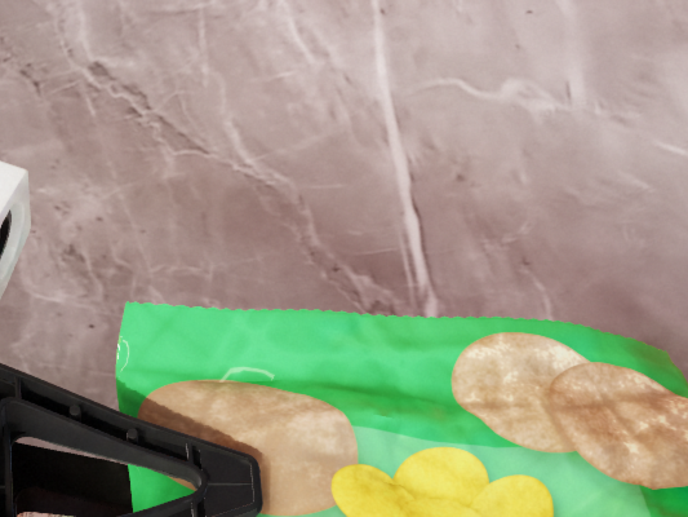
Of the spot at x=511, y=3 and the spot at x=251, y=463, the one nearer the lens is the spot at x=251, y=463.
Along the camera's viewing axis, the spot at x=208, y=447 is 608 millimeters out.
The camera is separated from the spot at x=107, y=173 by 923 millimeters.
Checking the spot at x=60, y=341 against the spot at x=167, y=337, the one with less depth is the spot at x=167, y=337.
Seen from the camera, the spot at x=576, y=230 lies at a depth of 898 millimeters.
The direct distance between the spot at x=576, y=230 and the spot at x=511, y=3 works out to 112 millimeters.
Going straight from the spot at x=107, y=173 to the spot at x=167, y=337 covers 296 millimeters.
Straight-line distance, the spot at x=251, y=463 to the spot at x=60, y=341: 284 millimeters.
